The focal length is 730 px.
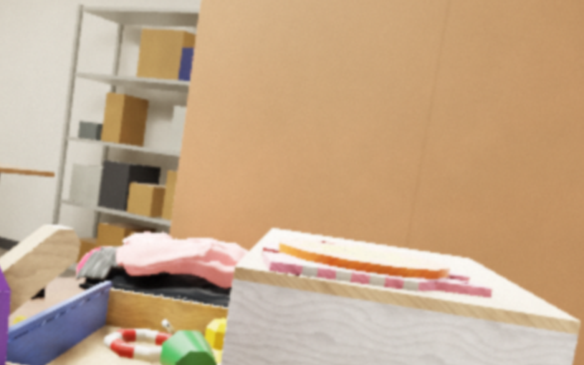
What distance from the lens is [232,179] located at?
114.8cm

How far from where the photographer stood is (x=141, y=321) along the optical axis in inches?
28.70

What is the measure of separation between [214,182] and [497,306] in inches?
30.73

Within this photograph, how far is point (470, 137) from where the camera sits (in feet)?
3.273

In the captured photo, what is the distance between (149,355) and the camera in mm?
618

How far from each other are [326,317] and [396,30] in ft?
2.303

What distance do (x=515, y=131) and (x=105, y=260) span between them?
0.562 m

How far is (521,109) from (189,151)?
507mm

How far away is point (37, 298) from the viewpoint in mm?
856

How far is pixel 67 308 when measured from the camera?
608 millimetres

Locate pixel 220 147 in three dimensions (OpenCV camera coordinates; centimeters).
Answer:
(-11.4, -5.3, 116.0)

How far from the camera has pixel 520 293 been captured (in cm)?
50.4

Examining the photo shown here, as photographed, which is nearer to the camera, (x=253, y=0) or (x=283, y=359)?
(x=283, y=359)

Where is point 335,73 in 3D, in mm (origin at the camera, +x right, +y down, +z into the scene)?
(60, -156, 1084)

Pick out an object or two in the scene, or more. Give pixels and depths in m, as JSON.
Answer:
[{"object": "sun", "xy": [419, 265], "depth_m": 0.470}, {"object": "bucket", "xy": [196, 360], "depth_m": 0.561}, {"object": "swimsuit", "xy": [270, 250], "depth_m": 0.489}, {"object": "pink clothing", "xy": [189, 251], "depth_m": 0.930}, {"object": "swim ring", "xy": [128, 341], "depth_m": 0.671}]

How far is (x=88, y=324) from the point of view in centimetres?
67.2
